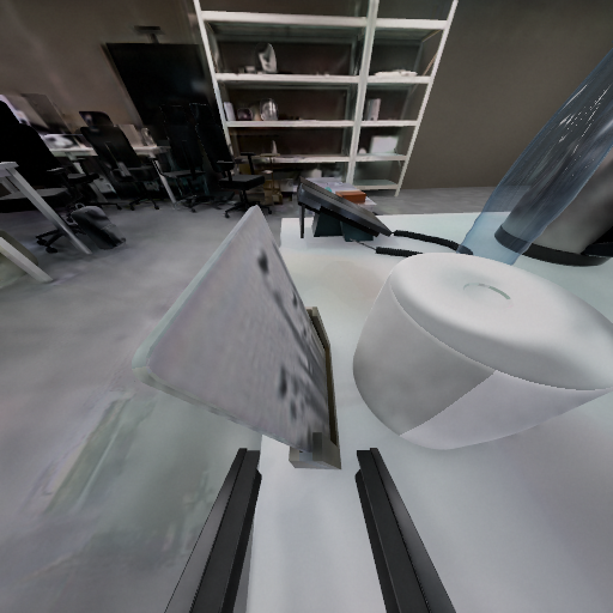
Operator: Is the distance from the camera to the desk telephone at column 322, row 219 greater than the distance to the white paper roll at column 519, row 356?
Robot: Yes
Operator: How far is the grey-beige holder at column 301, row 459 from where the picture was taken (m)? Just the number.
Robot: 0.084
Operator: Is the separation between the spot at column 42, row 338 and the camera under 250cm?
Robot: Yes
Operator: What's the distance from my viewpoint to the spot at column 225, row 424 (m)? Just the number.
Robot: 0.801
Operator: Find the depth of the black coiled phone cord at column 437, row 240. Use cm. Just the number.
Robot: 35.5
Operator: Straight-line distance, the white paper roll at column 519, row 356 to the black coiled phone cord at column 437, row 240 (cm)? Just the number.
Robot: 36.9
